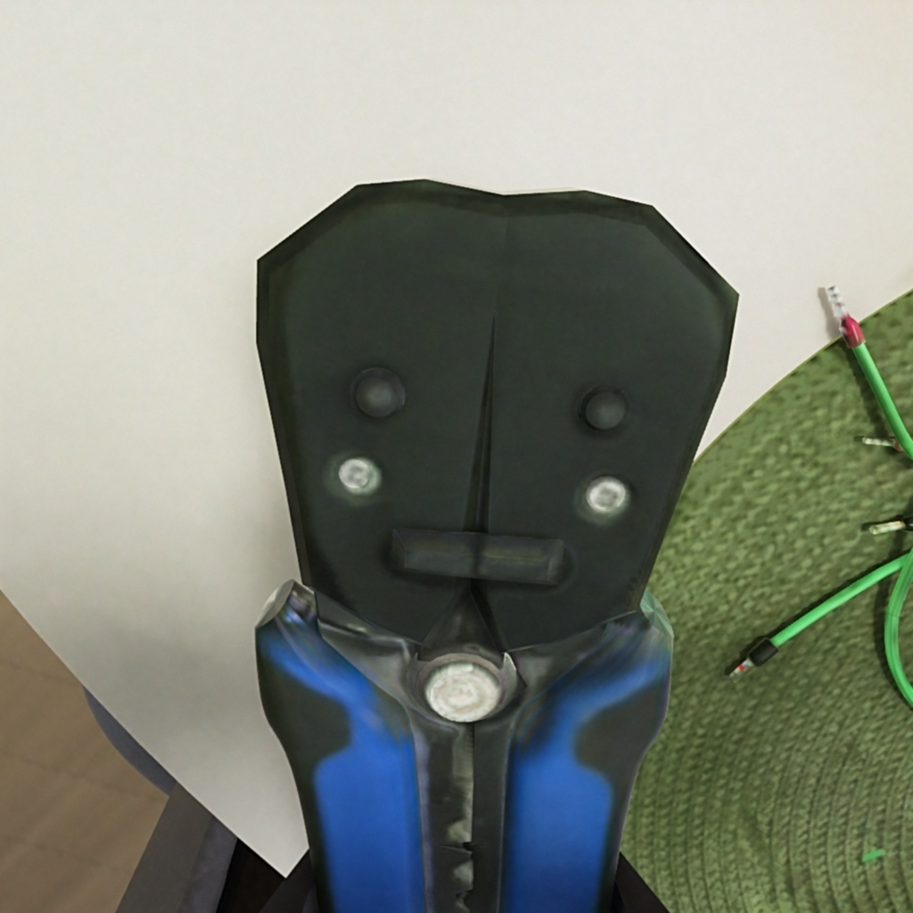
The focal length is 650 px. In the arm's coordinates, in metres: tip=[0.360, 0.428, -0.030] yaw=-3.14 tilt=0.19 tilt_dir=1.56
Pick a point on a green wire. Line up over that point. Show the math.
Green wire: pixel (901, 435)
Where the gripper would land: (461, 655)
Offset right in the image ≈ 0.105 m
Offset up in the image ≈ 0.068 m
Image right, in the arm's axes = (cos(yaw), sin(yaw)) = (cos(-3.14), sin(-3.14)) = (-1.000, -0.002)
Image up, in the arm's axes = (-sin(yaw), cos(yaw)) = (0.002, -1.000)
Move = offset right × image right + offset up × image up = 0.105 × (-1.000, -0.002) + 0.068 × (0.002, -1.000) = (-0.105, -0.068) m
Target = tip + move = (0.360, 0.428) + (-0.105, -0.068) = (0.255, 0.360) m
Length of the move = √((-0.105)² + (-0.068)²) = 0.125 m
Already lined up (within 0.02 m)? 0.125 ≥ 0.02, so no
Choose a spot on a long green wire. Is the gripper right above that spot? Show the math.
Long green wire: pixel (908, 692)
Where the gripper would land: (461, 655)
Offset right in the image ≈ 0.124 m
Offset up in the image ≈ -0.008 m
Image right, in the arm's axes = (cos(yaw), sin(yaw)) = (cos(-3.14), sin(-3.14)) = (-1.000, -0.002)
Image up, in the arm's axes = (-sin(yaw), cos(yaw)) = (0.002, -1.000)
Move = offset right × image right + offset up × image up = 0.124 × (-1.000, -0.002) + (-0.008) × (0.002, -1.000) = (-0.124, 0.008) m
Target = tip + move = (0.360, 0.428) + (-0.124, 0.008) = (0.236, 0.436) m
Length of the move = √((-0.124)² + 0.008²) = 0.124 m
Lined up (within 0.02 m)? 0.124 ≥ 0.02, so no
